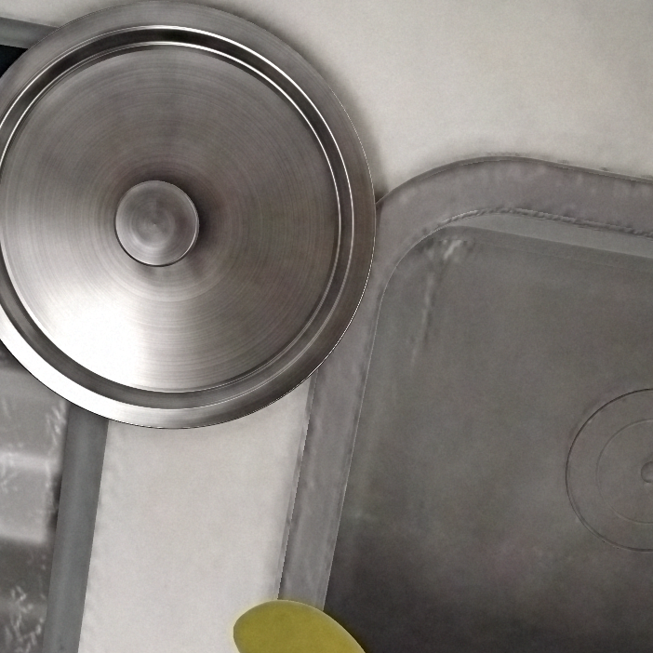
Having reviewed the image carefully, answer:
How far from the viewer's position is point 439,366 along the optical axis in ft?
0.82

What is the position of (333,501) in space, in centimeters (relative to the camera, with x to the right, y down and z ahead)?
(0.2, 4.4, 18.0)

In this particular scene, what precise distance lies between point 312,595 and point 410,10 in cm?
14.5

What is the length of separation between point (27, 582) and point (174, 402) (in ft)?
0.21

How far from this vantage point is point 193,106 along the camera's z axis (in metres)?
0.17

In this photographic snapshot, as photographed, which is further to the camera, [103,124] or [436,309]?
[436,309]

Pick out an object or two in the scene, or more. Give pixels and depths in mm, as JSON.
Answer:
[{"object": "silver pot lid", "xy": [192, 139], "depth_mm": 168}]

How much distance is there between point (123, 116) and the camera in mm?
168

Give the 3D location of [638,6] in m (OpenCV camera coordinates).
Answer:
(0.072, -0.074, 0.169)

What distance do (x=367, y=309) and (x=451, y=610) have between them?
0.14 meters

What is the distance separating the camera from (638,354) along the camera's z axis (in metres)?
0.25

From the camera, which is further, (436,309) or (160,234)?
(436,309)

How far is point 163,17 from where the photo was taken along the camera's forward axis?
0.16 metres

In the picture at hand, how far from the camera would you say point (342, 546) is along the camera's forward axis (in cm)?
25.7

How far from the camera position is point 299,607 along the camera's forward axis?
0.13 metres

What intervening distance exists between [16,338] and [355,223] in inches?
3.39

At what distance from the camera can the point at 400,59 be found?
171 millimetres
